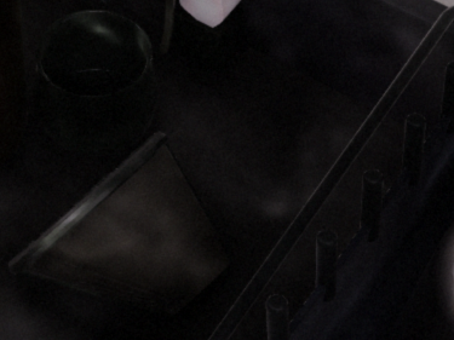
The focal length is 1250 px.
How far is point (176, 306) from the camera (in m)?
0.72
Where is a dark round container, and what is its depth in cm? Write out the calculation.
Position in the image: (81, 52)
Edges: (95, 9), (95, 156)
Apparent size = 156 - 9 = 147 px
Real size ≈ 9.2 cm
Distance from the camera = focal length · real size / apparent size = 1250 · 9.2 / 147 = 78.2 cm
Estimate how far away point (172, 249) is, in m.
0.70
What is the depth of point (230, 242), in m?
0.76
